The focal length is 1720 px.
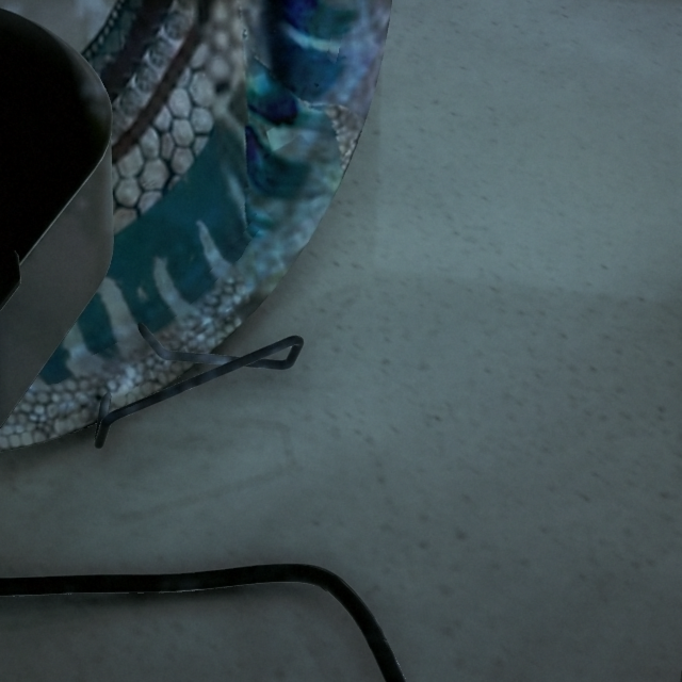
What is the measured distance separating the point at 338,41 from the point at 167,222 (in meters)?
0.118

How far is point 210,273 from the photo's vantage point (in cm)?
72.2

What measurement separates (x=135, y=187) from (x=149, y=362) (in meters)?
0.071

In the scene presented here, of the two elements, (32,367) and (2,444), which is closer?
(32,367)

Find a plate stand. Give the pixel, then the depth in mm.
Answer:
[295, 343], 671 mm

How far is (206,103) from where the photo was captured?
71.6cm

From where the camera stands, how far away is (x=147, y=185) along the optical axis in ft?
2.298

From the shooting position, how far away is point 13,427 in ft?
2.149

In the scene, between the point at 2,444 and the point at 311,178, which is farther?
the point at 311,178

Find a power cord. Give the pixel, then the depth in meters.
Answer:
(198, 579), 0.625 meters

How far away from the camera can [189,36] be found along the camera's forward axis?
2.321 ft

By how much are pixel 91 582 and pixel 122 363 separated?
106 mm

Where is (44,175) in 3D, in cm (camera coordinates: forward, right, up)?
(26.2, -4.5, 2.5)

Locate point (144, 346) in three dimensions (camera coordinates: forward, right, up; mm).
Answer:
(697, -80, -2)

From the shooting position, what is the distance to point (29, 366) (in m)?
0.271

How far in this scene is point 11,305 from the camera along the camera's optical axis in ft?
0.842

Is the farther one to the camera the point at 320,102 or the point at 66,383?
the point at 320,102

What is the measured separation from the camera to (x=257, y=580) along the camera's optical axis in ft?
2.049

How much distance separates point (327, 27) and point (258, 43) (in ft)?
0.128
